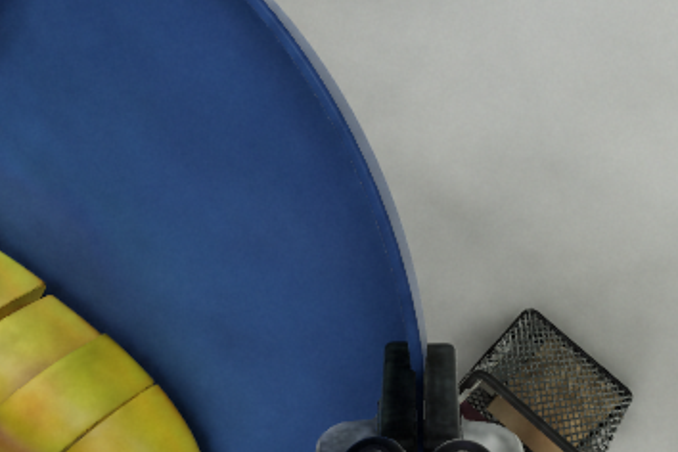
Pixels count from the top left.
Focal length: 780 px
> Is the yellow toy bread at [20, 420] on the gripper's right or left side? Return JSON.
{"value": "left"}
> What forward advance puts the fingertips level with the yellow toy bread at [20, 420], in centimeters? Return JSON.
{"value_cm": 2.5}
